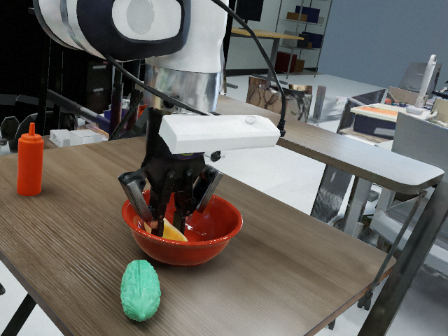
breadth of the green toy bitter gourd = 42 millimeters
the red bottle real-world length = 112 millimeters
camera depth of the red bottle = 646 millimeters
